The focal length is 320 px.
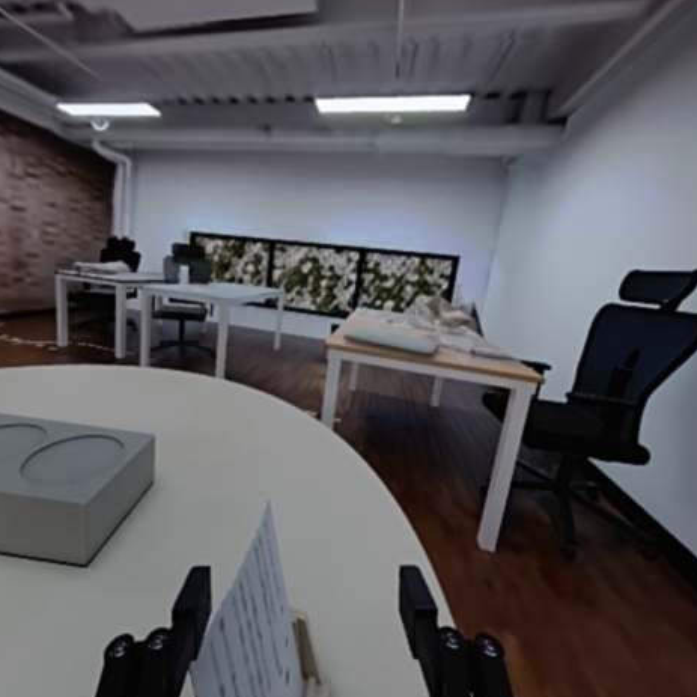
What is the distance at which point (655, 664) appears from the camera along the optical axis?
1.17m

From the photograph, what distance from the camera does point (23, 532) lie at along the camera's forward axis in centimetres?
26.2

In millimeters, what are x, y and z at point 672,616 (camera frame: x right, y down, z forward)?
(1073, 911, 1358)

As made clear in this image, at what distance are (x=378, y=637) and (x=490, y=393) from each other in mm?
1712

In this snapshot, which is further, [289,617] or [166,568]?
[166,568]

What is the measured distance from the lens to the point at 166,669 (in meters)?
0.09

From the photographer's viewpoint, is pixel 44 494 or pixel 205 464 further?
pixel 205 464

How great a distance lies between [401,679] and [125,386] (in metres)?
0.65

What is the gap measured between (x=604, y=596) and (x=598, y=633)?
186 mm

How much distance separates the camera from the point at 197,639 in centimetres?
10.7

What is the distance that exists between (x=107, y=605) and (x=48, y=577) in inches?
2.58

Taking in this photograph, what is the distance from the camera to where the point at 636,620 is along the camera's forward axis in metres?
1.30

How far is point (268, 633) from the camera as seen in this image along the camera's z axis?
0.18m

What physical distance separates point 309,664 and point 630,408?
153.2 cm

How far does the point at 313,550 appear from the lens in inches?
13.88

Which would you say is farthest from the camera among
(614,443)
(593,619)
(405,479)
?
(405,479)

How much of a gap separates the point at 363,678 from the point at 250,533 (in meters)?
0.16

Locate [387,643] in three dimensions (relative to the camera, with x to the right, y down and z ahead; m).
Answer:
(0.024, 0.237, 0.286)

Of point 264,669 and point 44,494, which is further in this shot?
point 44,494

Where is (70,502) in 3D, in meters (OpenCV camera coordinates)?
(-0.249, 0.135, 0.259)

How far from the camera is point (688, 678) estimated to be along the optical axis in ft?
3.81

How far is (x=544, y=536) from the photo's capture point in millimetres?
1612

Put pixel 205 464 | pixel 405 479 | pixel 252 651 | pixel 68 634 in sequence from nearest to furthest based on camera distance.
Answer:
pixel 252 651 → pixel 68 634 → pixel 205 464 → pixel 405 479
